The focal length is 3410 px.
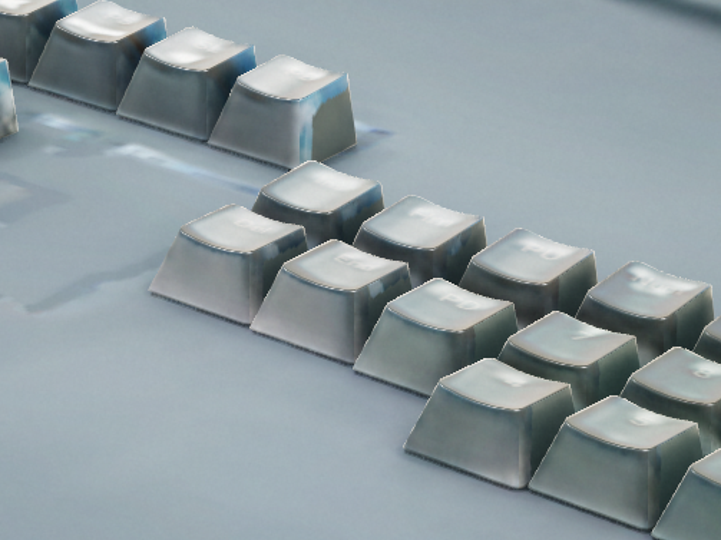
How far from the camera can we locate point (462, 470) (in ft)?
1.456

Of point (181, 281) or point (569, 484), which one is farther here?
point (181, 281)

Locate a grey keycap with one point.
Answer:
[238, 278]

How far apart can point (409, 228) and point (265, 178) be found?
0.048m

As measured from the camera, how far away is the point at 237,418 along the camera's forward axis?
0.452 metres

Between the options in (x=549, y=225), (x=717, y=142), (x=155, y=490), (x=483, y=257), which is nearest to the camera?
(x=155, y=490)

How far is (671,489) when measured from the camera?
1.432 feet

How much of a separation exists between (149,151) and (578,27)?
0.106 m

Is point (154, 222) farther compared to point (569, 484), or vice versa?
point (154, 222)

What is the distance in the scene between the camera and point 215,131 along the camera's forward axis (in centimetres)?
54.1

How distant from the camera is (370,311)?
472 mm

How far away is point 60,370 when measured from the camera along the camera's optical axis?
460 mm

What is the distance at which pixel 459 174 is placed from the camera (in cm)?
54.1

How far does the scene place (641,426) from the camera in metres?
0.441

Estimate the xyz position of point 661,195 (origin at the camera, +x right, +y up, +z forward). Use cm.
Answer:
(4.8, 1.2, 54.1)

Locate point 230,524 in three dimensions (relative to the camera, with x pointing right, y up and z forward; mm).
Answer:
(-16, -32, 424)

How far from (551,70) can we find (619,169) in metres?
0.046

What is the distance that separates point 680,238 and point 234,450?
10.9 centimetres
